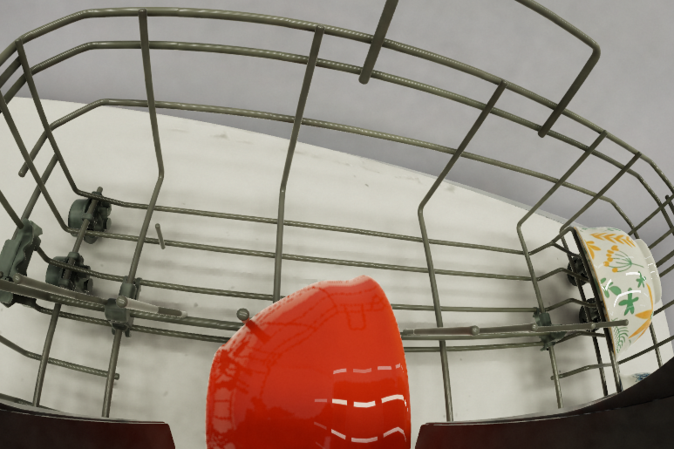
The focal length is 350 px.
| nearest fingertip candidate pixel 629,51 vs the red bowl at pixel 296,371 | red bowl at pixel 296,371 |
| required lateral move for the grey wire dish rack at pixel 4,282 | left |
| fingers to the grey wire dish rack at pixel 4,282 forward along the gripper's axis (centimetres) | 4.0 |
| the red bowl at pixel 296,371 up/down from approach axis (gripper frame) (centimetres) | up by 2.2 |
